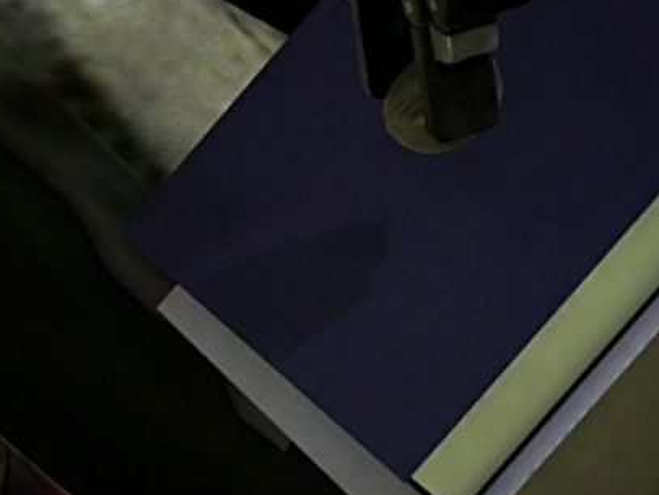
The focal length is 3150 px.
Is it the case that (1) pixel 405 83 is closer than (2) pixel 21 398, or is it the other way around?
(1) pixel 405 83

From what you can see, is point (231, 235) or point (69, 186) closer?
point (231, 235)

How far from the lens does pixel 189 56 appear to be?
5.450 ft

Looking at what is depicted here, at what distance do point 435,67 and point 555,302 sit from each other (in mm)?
76

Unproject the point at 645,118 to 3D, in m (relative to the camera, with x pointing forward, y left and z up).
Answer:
(0.925, -0.093, 0.038)

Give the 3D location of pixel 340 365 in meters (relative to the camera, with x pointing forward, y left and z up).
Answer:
(0.951, -0.003, -0.036)

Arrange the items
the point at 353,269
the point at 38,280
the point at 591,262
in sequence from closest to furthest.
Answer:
the point at 591,262 → the point at 353,269 → the point at 38,280

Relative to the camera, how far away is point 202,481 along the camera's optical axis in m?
1.772

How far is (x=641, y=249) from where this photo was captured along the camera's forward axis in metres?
0.905

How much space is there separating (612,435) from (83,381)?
86.0 centimetres

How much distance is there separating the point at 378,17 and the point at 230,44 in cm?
73.2

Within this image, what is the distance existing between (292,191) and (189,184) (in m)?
0.060

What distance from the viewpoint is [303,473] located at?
44.05 inches

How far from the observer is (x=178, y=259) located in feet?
3.461

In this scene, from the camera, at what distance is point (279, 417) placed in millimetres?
1002

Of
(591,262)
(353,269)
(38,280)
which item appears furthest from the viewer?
(38,280)

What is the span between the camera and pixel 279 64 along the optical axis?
109.2 centimetres

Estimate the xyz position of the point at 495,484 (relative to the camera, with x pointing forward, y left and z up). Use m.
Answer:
(0.906, -0.048, -0.068)

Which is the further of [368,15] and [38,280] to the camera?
[38,280]

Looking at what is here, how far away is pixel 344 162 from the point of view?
1.023m

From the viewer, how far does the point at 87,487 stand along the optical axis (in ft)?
5.725
